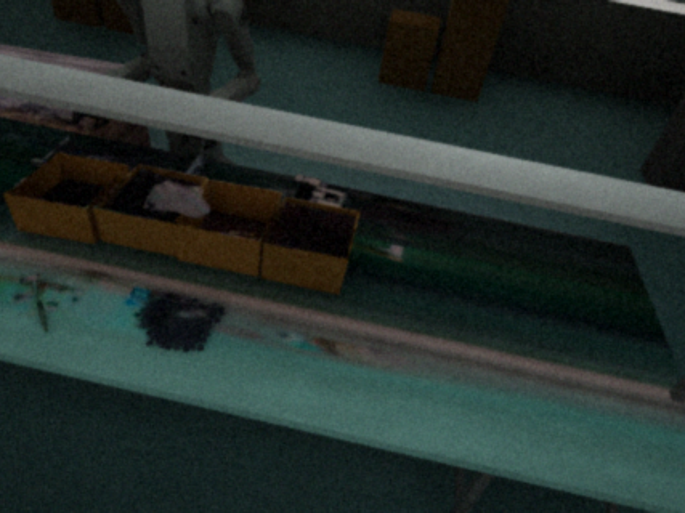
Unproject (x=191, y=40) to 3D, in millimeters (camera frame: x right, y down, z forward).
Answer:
(-636, -912, 2147)

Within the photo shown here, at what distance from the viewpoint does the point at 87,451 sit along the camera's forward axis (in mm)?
2060

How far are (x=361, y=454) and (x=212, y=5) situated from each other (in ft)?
6.51

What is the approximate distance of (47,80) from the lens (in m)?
1.77

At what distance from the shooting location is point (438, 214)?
236.0 centimetres

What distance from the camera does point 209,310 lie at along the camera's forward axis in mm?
1735

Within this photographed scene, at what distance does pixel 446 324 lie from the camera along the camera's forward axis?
6.050 ft

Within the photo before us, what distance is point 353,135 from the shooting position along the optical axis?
5.743 feet

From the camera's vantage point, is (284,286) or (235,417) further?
(235,417)

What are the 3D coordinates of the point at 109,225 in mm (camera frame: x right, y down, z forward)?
(-858, -116, 1881)

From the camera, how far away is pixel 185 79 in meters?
2.23

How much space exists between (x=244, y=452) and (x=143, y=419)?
466 millimetres

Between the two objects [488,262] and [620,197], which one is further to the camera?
[488,262]

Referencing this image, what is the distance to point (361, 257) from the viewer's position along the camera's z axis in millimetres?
2066

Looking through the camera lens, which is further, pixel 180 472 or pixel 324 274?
pixel 180 472

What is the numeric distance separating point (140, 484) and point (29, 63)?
1.64m

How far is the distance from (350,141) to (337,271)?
17.99 inches
